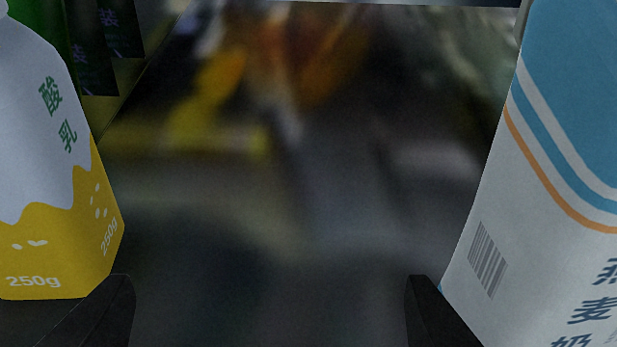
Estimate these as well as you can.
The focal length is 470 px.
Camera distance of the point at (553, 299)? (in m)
0.13 metres

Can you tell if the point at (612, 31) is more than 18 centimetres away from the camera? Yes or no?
no

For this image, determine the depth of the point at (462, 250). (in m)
0.16 metres

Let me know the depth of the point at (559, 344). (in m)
0.14 metres

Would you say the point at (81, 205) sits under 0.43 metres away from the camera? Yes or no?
yes

